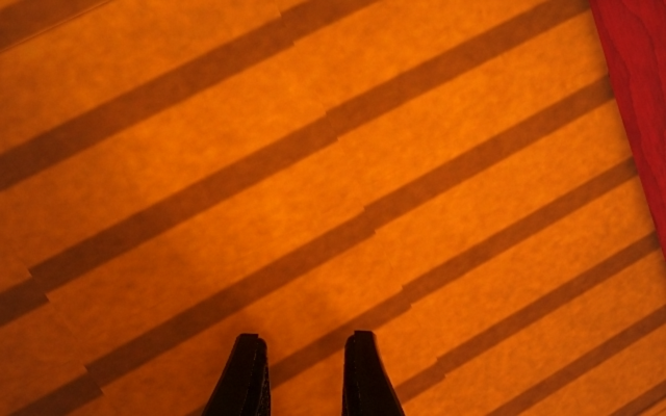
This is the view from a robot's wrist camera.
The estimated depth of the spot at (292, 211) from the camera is 15.5 cm.
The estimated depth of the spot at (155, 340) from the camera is 15.3 cm.
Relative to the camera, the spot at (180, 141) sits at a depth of 14.4 cm.
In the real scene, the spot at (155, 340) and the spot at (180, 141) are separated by 5.2 cm, point to point.
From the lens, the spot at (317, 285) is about 16.1 cm away.
